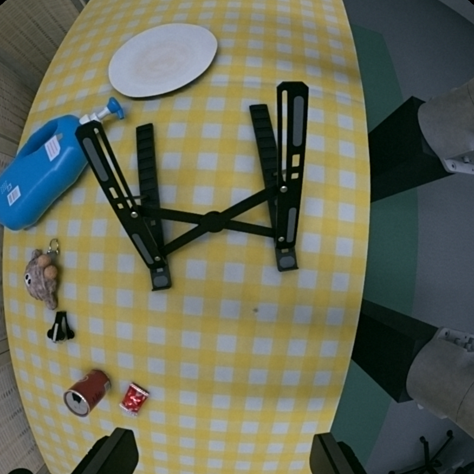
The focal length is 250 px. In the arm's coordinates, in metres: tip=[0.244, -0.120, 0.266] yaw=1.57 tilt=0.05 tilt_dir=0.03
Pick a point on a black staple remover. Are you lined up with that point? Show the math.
Black staple remover: at (59, 331)
Where the gripper would land: (232, 312)
Gap right in the image: about -0.294 m
Gap up in the image: about -0.038 m
Image right, in the arm's axes = (cos(yaw), sin(yaw)) = (cos(1.57), sin(1.57)) = (0.001, 1.000)
Image up, in the arm's axes = (-sin(yaw), cos(yaw)) = (-1.000, 0.001)
Move = gap right * image right + gap up * image up = -0.294 * (0.001, 1.000) + (-0.038) * (-1.000, 0.001) = (0.038, -0.294) m
Goal = tip + move = (0.244, -0.120) + (0.038, -0.294) = (0.282, -0.414) m
Length of the move = sqrt(0.038^2 + (-0.294)^2) = 0.296 m
Lined up (within 0.02 m)? 0.296 >= 0.02, so no
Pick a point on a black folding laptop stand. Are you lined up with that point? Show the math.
Black folding laptop stand: at (281, 192)
Where the gripper would land: (232, 312)
Gap right in the image: about 0.056 m
Gap up in the image: about 0.155 m
Image right, in the arm's axes = (cos(yaw), sin(yaw)) = (cos(1.57), sin(1.57)) = (0.001, 1.000)
Image up, in the arm's axes = (-sin(yaw), cos(yaw)) = (-1.000, 0.001)
Move = gap right * image right + gap up * image up = 0.056 * (0.001, 1.000) + 0.155 * (-1.000, 0.001) = (-0.155, 0.056) m
Goal = tip + move = (0.244, -0.120) + (-0.155, 0.056) = (0.089, -0.064) m
Length of the move = sqrt((-0.155)^2 + 0.056^2) = 0.165 m
Lined up (within 0.02 m)? 0.165 >= 0.02, so no
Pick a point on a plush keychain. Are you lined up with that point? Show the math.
Plush keychain: at (37, 273)
Where the gripper would land: (232, 312)
Gap right in the image: about -0.320 m
Gap up in the image: about 0.061 m
Image right, in the arm's axes = (cos(yaw), sin(yaw)) = (cos(1.57), sin(1.57)) = (0.001, 1.000)
Image up, in the arm's axes = (-sin(yaw), cos(yaw)) = (-1.000, 0.001)
Move = gap right * image right + gap up * image up = -0.320 * (0.001, 1.000) + 0.061 * (-1.000, 0.001) = (-0.061, -0.320) m
Goal = tip + move = (0.244, -0.120) + (-0.061, -0.320) = (0.183, -0.440) m
Length of the move = sqrt((-0.061)^2 + (-0.320)^2) = 0.326 m
Lined up (within 0.02 m)? 0.326 >= 0.02, so no
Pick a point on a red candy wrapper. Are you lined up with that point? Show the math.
Red candy wrapper: at (140, 396)
Where the gripper would land: (232, 312)
Gap right in the image: about -0.158 m
Gap up in the image: about -0.151 m
Image right, in the arm's axes = (cos(yaw), sin(yaw)) = (cos(1.57), sin(1.57)) = (0.001, 1.000)
Image up, in the arm's axes = (-sin(yaw), cos(yaw)) = (-1.000, 0.001)
Move = gap right * image right + gap up * image up = -0.158 * (0.001, 1.000) + (-0.151) * (-1.000, 0.001) = (0.151, -0.158) m
Goal = tip + move = (0.244, -0.120) + (0.151, -0.158) = (0.395, -0.278) m
Length of the move = sqrt(0.151^2 + (-0.158)^2) = 0.219 m
Lined up (within 0.02 m)? 0.219 >= 0.02, so no
